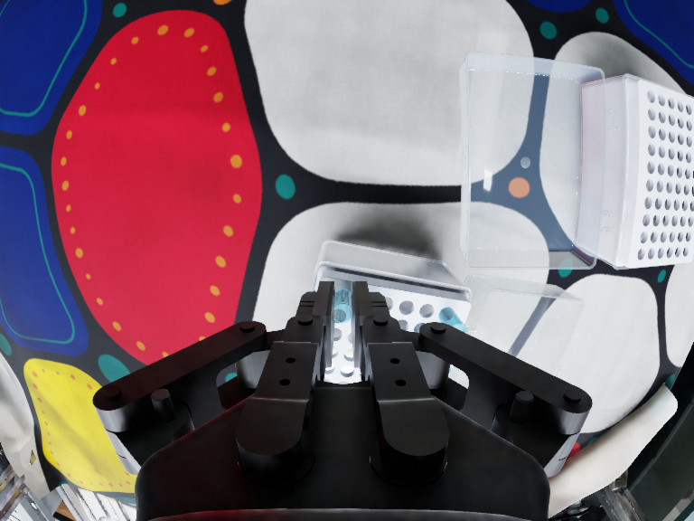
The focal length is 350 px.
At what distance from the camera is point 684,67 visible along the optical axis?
0.17m

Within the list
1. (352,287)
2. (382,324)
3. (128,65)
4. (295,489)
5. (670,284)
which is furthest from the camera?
(670,284)

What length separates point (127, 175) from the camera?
204 mm

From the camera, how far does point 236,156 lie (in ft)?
0.67

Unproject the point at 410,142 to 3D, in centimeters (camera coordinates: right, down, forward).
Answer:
(3.8, -7.1, 20.3)

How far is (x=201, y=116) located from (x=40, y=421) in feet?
1.35

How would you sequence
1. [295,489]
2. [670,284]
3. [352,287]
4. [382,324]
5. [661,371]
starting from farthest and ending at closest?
[661,371], [670,284], [352,287], [382,324], [295,489]

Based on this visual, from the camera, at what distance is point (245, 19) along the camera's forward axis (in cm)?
17.7

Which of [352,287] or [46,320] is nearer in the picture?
[352,287]

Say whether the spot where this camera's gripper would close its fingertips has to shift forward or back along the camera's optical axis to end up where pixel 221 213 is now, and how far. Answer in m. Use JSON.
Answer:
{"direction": "forward", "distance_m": 0.062}

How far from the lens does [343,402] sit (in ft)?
0.25

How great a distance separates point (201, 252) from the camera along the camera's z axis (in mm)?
222

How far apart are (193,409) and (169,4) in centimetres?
23.8

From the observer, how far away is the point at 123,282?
0.23 metres

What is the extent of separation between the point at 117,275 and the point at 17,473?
340mm

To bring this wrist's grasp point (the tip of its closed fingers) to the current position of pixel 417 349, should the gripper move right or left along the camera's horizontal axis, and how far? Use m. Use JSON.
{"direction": "right", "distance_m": 0.024}

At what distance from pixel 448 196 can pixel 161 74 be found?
7.96 inches

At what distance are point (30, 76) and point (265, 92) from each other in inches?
8.32

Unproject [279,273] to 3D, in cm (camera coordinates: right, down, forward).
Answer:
(-4.4, 0.9, 22.7)

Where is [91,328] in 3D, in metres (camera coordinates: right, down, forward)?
(-0.215, 0.057, 0.240)

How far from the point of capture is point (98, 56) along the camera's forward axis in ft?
0.58

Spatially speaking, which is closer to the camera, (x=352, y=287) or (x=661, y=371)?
(x=352, y=287)

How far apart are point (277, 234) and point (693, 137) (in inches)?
11.24

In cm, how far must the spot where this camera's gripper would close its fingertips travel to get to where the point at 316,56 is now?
14.6

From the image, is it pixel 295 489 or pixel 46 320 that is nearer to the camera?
pixel 295 489

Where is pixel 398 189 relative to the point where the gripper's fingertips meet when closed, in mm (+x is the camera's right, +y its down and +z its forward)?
(33, -64, 59)

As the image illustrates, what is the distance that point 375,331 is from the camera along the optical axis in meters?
0.11
